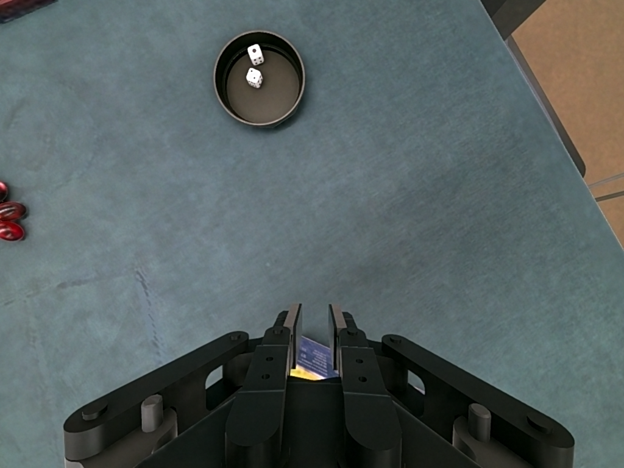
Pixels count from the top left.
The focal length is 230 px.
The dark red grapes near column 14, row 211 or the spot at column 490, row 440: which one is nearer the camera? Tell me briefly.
It's the spot at column 490, row 440.
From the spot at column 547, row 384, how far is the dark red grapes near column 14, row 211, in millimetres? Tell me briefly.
Just about 564 mm.
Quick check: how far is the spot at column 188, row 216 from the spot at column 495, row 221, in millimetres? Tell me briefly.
Looks like 308 mm.
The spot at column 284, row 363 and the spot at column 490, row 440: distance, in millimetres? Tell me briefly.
Approximately 61 mm.
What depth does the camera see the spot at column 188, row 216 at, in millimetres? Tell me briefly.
It's 235 mm away.
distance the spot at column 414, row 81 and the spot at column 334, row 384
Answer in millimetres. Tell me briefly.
Around 263 mm.
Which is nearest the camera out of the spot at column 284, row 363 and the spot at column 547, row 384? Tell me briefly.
Should be the spot at column 284, row 363.
